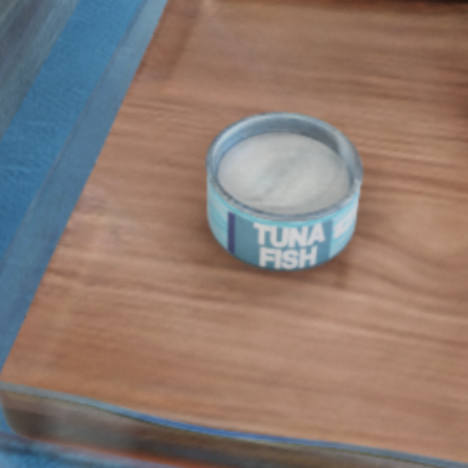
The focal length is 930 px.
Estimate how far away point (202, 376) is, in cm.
34.6
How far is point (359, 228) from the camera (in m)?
0.40
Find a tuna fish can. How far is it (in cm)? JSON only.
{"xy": [275, 214], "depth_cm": 36.3}
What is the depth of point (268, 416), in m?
0.33
